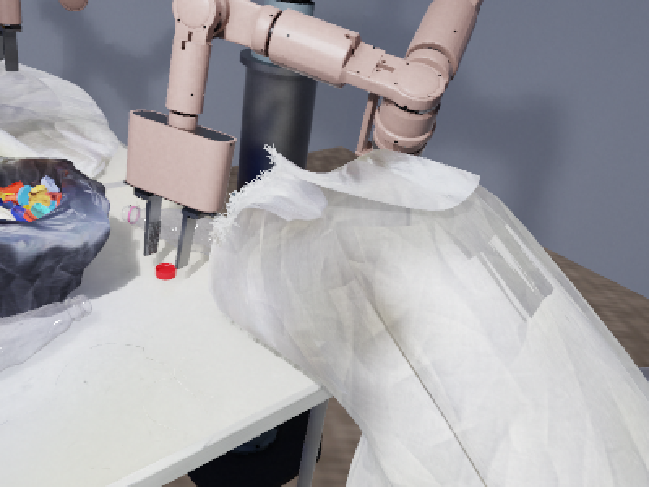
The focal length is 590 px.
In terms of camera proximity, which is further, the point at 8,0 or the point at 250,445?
the point at 250,445

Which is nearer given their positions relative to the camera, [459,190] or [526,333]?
[526,333]

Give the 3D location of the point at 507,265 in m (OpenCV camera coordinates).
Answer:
(0.182, 0.022, 0.597)

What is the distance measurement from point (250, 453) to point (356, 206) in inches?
51.57

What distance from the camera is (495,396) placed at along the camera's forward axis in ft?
1.746

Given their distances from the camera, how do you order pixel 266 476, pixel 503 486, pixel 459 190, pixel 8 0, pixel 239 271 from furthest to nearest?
1. pixel 266 476
2. pixel 8 0
3. pixel 239 271
4. pixel 459 190
5. pixel 503 486

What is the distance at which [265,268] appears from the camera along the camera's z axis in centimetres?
66.0

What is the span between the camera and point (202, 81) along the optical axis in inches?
28.89

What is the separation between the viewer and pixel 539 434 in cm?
52.4

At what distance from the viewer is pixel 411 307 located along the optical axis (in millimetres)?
556

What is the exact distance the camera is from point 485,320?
0.545 meters

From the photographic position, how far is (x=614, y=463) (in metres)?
0.531

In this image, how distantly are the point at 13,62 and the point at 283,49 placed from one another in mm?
833

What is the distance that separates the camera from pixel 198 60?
719mm

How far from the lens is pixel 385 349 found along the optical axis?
22.00 inches

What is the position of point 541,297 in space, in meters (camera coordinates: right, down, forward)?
(0.217, 0.055, 0.601)

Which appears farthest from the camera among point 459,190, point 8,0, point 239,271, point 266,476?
point 266,476

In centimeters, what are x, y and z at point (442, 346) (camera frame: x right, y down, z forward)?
(10.8, 9.5, 54.6)

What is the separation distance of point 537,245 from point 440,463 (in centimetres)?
29.0

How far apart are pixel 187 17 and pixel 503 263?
46.2cm

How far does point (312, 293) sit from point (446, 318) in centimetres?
14.2

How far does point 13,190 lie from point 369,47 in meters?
0.511

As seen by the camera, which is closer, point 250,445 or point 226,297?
point 226,297
